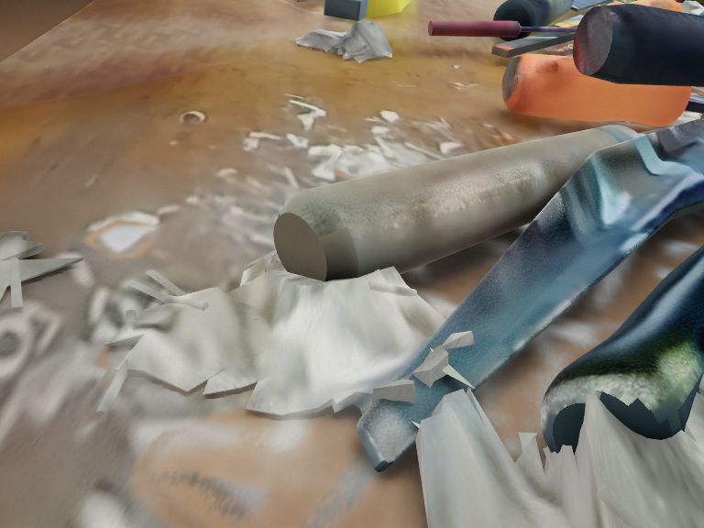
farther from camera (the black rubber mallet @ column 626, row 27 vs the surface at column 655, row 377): black rubber mallet @ column 626, row 27
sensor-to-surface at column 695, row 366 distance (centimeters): 12.4
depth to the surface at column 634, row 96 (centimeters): 30.2
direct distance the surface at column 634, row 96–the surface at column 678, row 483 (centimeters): 23.0
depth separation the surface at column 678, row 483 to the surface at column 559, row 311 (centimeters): 5.4
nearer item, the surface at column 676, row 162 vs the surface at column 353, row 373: surface at column 353, row 373
